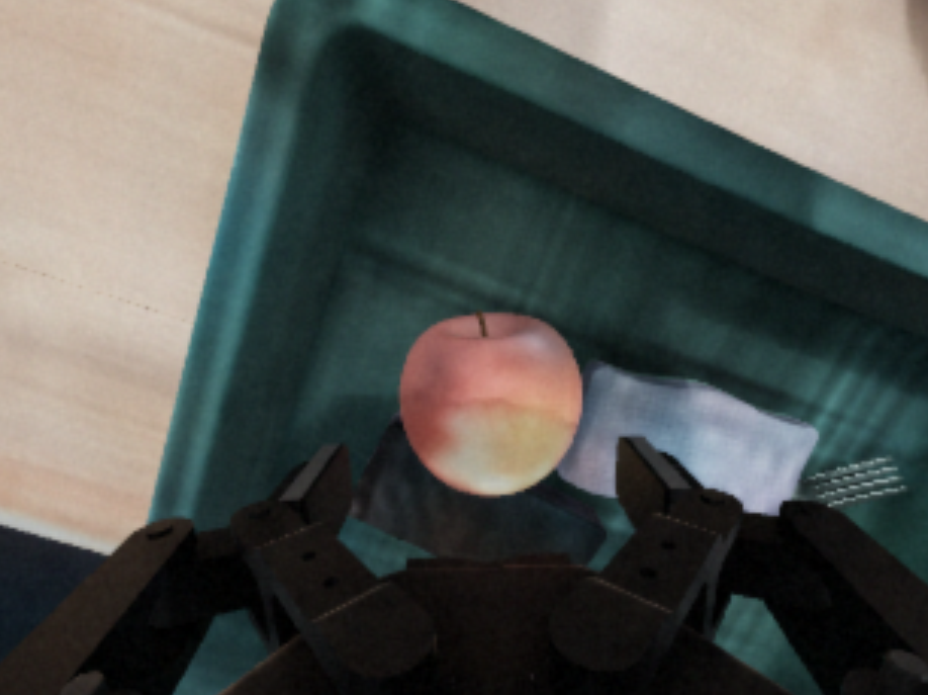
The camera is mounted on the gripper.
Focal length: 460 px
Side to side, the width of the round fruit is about 2.7 inches.
